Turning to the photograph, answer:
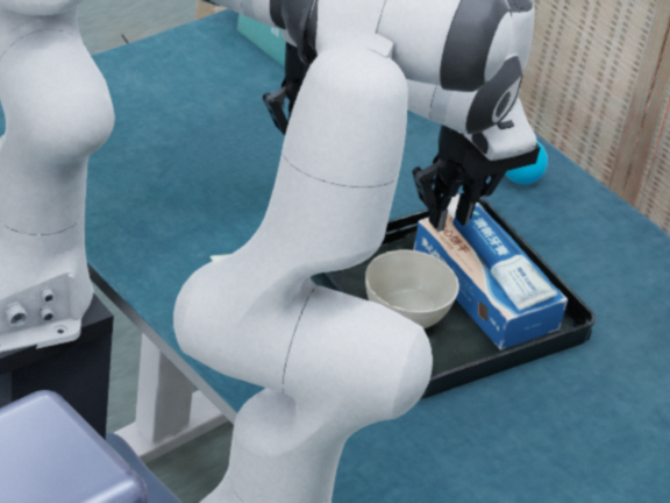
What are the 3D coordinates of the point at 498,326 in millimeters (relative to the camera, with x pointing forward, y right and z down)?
(2391, 204, 94)

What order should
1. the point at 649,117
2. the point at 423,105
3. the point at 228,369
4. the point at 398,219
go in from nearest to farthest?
the point at 228,369 < the point at 423,105 < the point at 398,219 < the point at 649,117

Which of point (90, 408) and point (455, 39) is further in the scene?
point (90, 408)

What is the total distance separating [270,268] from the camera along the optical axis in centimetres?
177.6

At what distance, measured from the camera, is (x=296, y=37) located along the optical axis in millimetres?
1777

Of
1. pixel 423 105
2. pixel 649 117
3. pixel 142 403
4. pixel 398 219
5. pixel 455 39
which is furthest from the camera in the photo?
pixel 142 403

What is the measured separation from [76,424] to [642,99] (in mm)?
1170

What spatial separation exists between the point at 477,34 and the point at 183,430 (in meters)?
1.61

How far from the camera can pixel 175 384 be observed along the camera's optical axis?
3.12m

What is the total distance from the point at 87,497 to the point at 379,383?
0.46 meters

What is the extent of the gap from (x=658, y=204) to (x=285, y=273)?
1.36m

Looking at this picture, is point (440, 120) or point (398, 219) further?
point (398, 219)

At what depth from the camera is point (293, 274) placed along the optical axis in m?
1.77

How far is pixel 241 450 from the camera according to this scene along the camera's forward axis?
1911 mm

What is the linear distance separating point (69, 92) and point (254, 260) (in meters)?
0.37

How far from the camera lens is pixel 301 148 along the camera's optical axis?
67.84 inches

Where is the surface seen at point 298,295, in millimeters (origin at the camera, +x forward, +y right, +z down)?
(1815, -35, 41)

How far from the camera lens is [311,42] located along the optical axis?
1.76m

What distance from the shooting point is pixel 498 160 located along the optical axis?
2.24m

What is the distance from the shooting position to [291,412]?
1.89m

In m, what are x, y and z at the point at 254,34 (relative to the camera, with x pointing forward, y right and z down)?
(2.853, -0.120, -0.323)

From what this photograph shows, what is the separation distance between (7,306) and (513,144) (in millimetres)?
621
